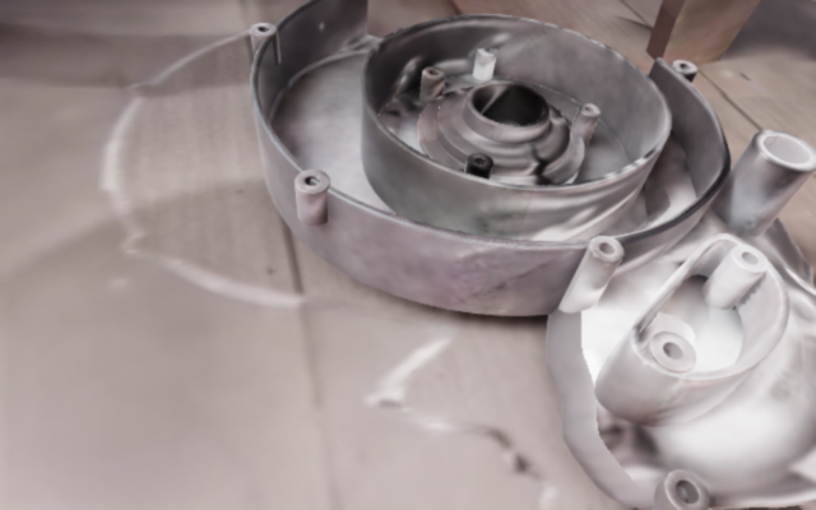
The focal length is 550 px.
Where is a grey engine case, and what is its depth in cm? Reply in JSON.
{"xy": [582, 137], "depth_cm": 33.1}
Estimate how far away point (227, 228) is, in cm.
29.9
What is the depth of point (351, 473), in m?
0.220
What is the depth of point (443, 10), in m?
0.483
